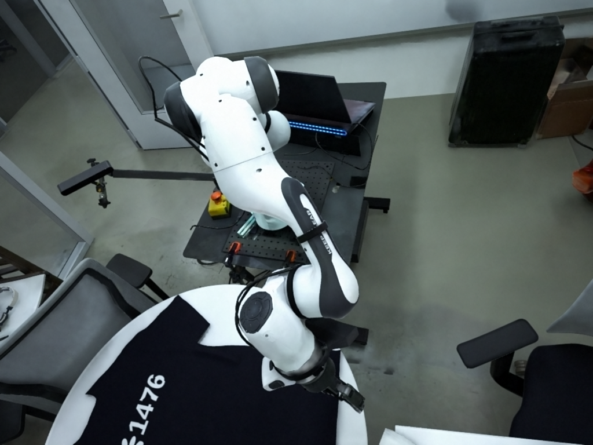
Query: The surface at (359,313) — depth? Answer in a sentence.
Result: From where the picture was taken, the surface at (359,313) is about 190 centimeters away.
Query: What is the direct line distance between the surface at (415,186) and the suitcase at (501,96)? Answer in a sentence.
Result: From the surface at (415,186) to the suitcase at (501,96) it is 67 centimeters.
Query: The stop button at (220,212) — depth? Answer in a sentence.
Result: Relative to the camera, the stop button at (220,212) sits at a depth of 139 centimeters.
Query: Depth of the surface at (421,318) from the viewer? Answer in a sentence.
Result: Seen from the camera, the surface at (421,318) lies at a depth of 182 centimeters.
